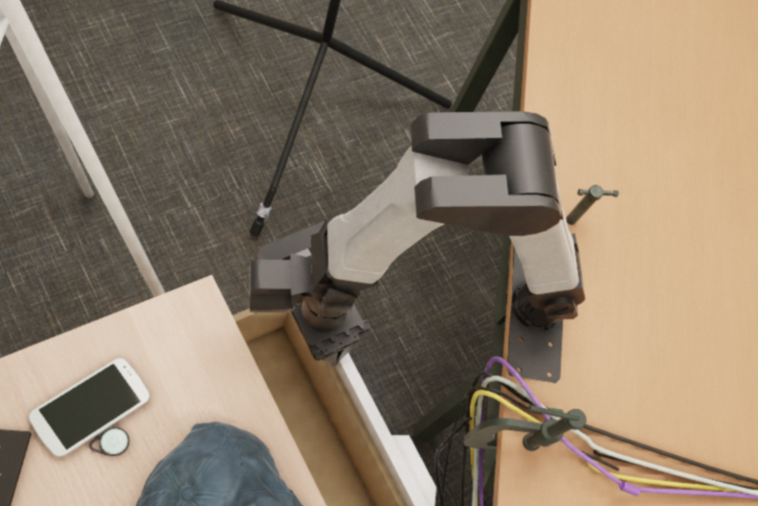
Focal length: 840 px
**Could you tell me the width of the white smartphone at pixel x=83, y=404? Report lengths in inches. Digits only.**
2.6

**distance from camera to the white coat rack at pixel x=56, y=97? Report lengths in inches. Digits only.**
34.8

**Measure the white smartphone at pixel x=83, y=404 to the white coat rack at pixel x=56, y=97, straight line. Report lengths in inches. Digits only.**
13.9

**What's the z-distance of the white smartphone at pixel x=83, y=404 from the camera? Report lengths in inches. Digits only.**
39.2

